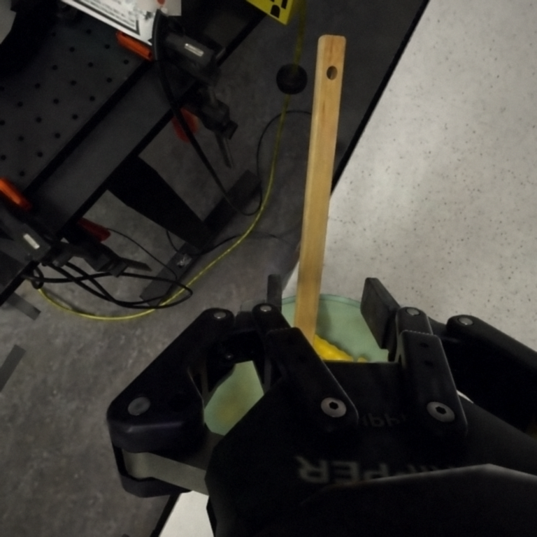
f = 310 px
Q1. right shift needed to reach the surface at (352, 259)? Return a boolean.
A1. True

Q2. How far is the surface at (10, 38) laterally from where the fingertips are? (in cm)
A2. 29.7 cm to the left

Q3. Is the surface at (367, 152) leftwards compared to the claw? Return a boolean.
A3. False

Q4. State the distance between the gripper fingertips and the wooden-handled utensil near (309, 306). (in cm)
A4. 3.6 cm

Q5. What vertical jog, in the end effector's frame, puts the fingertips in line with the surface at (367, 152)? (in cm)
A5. 6.9 cm up

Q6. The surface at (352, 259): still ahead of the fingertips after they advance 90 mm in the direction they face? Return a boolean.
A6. True

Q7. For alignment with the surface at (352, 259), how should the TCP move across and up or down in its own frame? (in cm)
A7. 5.2 cm to the right / 3.0 cm down

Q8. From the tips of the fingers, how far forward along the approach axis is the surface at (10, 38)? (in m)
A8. 0.214 m

